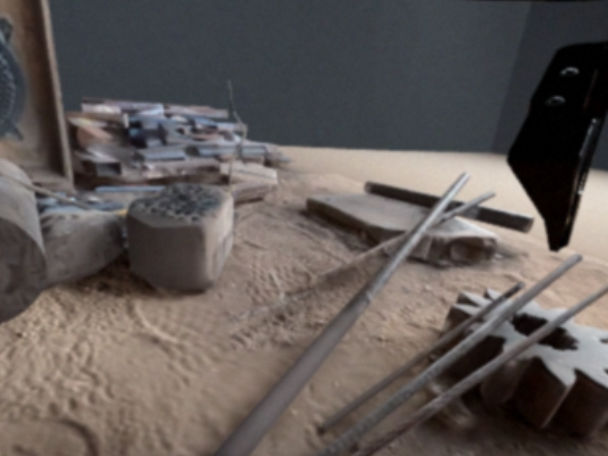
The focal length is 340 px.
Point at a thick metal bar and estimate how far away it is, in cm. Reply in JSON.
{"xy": [504, 220], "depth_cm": 74.7}
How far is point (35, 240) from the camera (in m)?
0.302
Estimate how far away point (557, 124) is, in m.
0.126
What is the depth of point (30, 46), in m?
0.640
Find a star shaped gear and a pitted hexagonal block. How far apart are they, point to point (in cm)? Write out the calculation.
Star shaped gear: at (581, 385), depth ≈ 34.1 cm
Pitted hexagonal block: at (186, 223), depth ≈ 47.5 cm
Difference in the image plane ≈ 45.7 cm
Depth difference = 47.5 - 34.1 = 13.4 cm
Total distance = √(difference in the image plane² + depth difference²) = √(45.7² + 13.4²) = 47.6 cm
